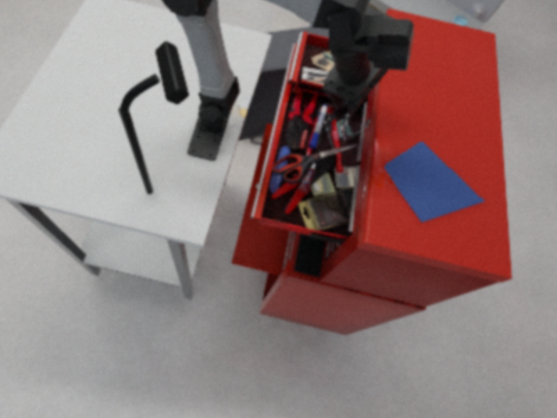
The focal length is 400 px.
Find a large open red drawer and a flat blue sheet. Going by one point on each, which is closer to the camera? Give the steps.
Large open red drawer: at (268, 204), depth: about 88.0 cm
Flat blue sheet: at (425, 186), depth: about 74.8 cm
Comparison: 74.8 < 88.0
Closer to the camera: flat blue sheet
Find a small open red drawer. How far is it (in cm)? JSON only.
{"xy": [310, 49], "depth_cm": 103.0}
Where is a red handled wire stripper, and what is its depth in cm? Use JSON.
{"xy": [328, 122], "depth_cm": 97.0}
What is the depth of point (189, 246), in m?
1.520
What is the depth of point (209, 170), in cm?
90.7
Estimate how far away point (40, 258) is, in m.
1.662
